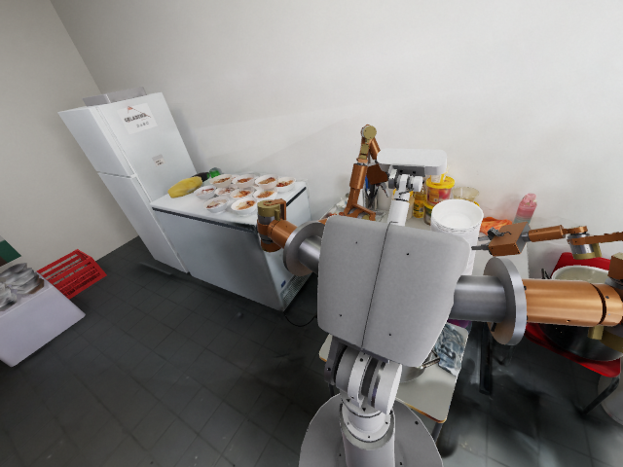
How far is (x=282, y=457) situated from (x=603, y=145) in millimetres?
2059

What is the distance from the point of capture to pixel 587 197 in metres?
1.21

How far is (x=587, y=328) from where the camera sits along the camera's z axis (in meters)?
1.08

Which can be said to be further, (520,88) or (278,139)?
(278,139)

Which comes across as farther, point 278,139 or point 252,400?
point 278,139

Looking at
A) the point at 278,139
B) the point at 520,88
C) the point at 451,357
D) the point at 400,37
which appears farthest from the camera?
the point at 278,139

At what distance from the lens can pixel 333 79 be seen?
1.50 metres

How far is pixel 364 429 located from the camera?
0.69 meters

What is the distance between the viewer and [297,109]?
1.73m

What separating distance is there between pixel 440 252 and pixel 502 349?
158.7 cm

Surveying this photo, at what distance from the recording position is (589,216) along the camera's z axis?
48.97 inches

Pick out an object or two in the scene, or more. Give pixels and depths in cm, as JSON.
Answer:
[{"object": "red chair", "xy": [534, 331], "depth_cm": 129.6}, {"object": "meal", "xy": [245, 202], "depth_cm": 173.6}, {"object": "white container", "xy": [470, 214], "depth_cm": 103.4}]

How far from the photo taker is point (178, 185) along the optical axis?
2077 millimetres

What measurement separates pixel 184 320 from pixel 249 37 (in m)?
2.14

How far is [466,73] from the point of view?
118.3 cm

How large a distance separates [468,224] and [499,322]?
0.63 meters

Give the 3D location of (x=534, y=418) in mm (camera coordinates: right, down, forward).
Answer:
(1115, 926, 1287)

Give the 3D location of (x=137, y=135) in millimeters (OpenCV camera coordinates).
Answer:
(-1340, -755, 1989)
